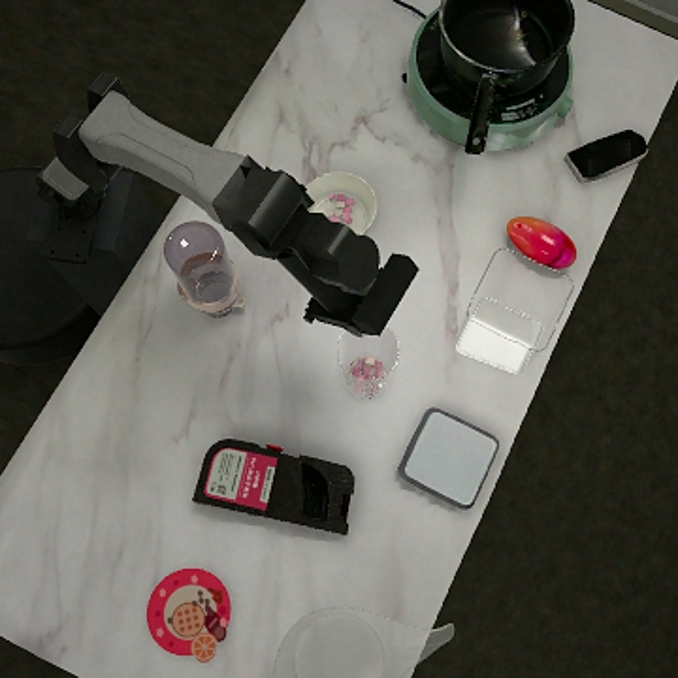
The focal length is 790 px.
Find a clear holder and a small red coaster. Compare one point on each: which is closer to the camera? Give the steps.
Clear holder: pixel (503, 309), depth ~ 124.4 cm
Small red coaster: pixel (202, 614), depth ~ 109.3 cm
Comparison: 109.3 < 124.4
Answer: small red coaster
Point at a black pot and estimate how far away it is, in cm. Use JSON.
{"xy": [505, 31], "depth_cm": 131.8}
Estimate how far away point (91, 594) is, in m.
1.099
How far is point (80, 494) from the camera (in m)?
1.139
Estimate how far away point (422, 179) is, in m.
1.308
